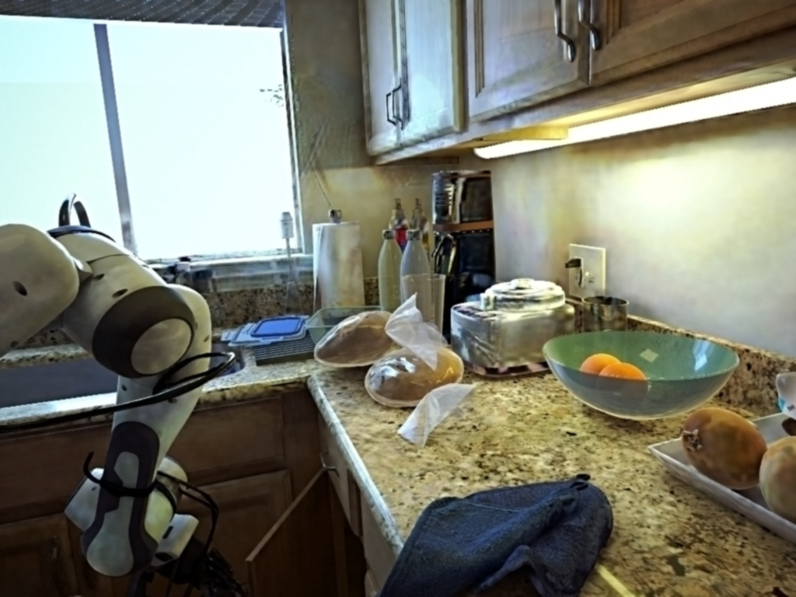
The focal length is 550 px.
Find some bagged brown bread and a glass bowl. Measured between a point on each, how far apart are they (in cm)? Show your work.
Bagged brown bread: at (408, 372), depth: about 98.4 cm
Glass bowl: at (686, 375), depth: about 94.2 cm
Gap across the image: about 47.9 cm
Depth gap = 98.4 - 94.2 = 4.2 cm
Distance = sqrt(gap across the image^2 + depth gap^2) = sqrt(47.9^2 + 4.2^2) = 48.1 cm
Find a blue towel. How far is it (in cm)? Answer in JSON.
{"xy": [436, 557], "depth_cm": 51.0}
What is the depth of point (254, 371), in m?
1.225
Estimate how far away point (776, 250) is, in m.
0.837
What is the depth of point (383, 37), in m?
1.493
